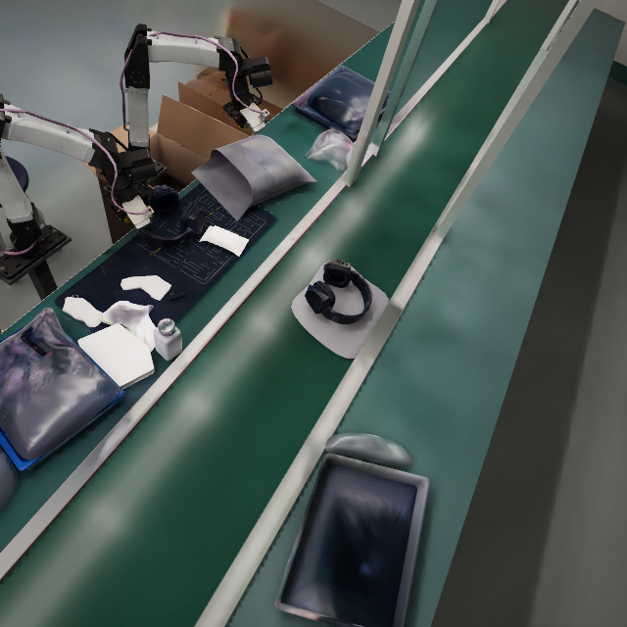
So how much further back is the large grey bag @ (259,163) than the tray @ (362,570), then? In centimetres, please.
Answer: 50
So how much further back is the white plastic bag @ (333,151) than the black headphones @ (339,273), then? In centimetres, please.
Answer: 37
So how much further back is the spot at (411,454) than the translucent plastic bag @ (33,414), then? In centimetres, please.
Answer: 22
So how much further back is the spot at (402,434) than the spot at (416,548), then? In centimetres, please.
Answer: 19
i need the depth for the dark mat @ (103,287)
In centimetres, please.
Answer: 128
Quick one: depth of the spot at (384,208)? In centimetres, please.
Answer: 173
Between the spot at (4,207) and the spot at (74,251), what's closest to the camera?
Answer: spot at (4,207)
